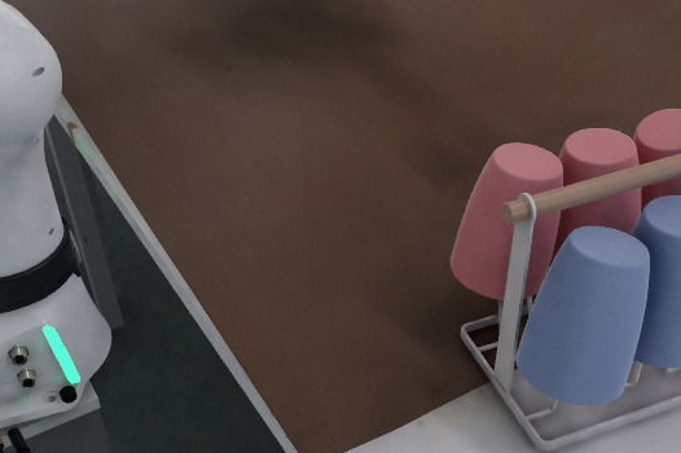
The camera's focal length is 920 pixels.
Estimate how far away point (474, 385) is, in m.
0.732
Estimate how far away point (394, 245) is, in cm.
87.3
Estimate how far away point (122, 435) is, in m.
1.689
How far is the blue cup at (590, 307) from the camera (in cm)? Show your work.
True size ≈ 12.0 cm
Endpoints: (560, 399), (617, 230)
Size in the image = √((617 − 560)² + (399 − 230)²) = 178 px
Depth = focal length × true size ÷ size in the image = 920 × 12.0 ÷ 178 = 62.0 cm
